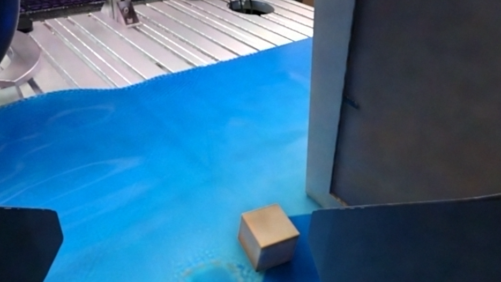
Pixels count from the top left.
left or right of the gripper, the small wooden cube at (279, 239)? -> From what I can see, right.
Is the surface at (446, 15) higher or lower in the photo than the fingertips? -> The surface at (446, 15) is higher in the photo.
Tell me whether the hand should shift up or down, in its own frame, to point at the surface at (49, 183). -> In the tool frame, the vertical direction toward the surface at (49, 183) is down.
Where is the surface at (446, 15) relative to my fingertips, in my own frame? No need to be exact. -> 10 cm right, 5 cm up and 6 cm forward to reach the surface at (446, 15).
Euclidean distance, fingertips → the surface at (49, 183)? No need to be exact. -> It's 23 cm.
